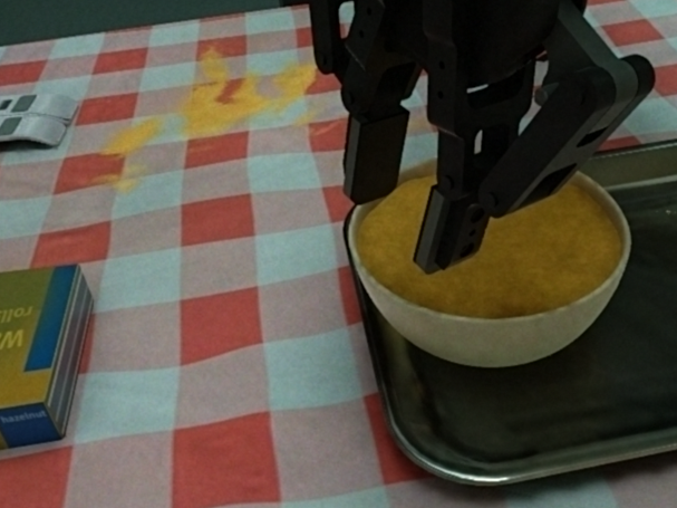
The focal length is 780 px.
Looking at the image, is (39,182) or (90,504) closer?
(90,504)

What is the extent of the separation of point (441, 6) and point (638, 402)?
19.7 centimetres

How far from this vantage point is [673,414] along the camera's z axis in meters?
0.31

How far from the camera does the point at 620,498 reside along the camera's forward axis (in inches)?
11.39

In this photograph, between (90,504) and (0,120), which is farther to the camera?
(0,120)

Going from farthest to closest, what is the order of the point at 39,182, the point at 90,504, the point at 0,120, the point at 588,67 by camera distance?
1. the point at 0,120
2. the point at 39,182
3. the point at 90,504
4. the point at 588,67

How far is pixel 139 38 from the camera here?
67.9 cm

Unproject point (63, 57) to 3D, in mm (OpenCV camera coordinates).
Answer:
(-228, -163, 662)

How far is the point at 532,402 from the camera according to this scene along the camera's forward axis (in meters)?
0.33

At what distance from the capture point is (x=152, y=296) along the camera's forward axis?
41.1 cm

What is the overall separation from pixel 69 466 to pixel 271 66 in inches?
14.49

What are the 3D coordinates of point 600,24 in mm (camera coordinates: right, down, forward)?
(212, -186, 614)

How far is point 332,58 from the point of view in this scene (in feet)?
0.90

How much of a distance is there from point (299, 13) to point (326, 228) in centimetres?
31.9

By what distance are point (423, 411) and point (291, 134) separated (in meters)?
0.25

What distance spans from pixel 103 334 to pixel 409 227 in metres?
0.16

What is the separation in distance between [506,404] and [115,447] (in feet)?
0.54

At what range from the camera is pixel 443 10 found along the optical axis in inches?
8.26

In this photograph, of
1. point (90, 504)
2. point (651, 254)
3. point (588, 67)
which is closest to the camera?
point (588, 67)

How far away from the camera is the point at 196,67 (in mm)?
622

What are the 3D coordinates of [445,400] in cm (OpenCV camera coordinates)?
(4.6, 6.2, 33.4)

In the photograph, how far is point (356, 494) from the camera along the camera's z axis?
305 millimetres
